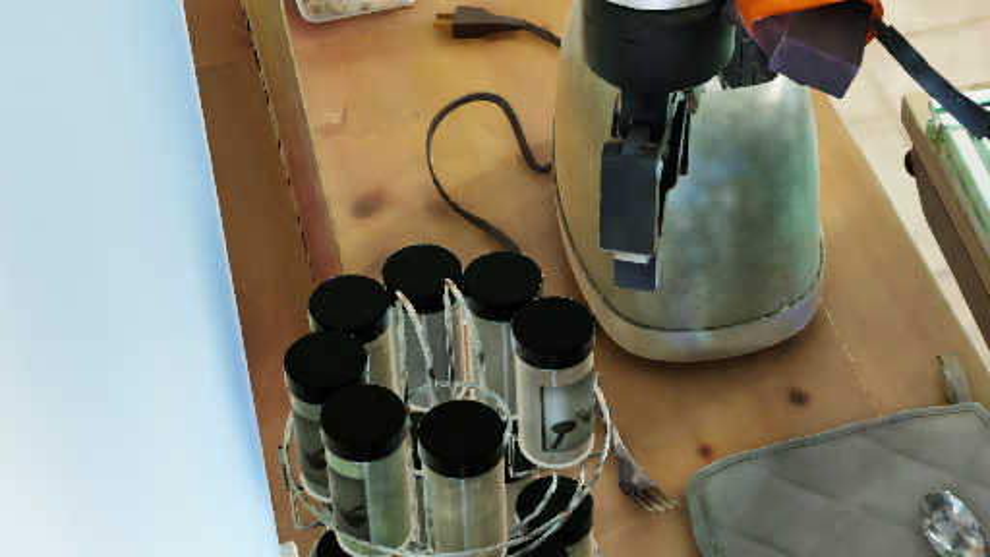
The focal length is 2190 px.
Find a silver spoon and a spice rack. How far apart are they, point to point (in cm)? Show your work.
Silver spoon: pixel (952, 523), depth ≈ 133.2 cm
Spice rack: pixel (608, 414), depth ≈ 119.8 cm
Offset across the image ≈ 22.9 cm
Depth offset = 133.2 - 119.8 = 13.4 cm
Straight-line distance = sqrt(offset across the image^2 + depth offset^2) = sqrt(22.9^2 + 13.4^2) = 26.5 cm
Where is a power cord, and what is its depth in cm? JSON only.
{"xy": [470, 217], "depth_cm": 156.5}
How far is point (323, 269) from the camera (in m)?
1.429
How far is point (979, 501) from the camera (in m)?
1.350
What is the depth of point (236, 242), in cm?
158.0
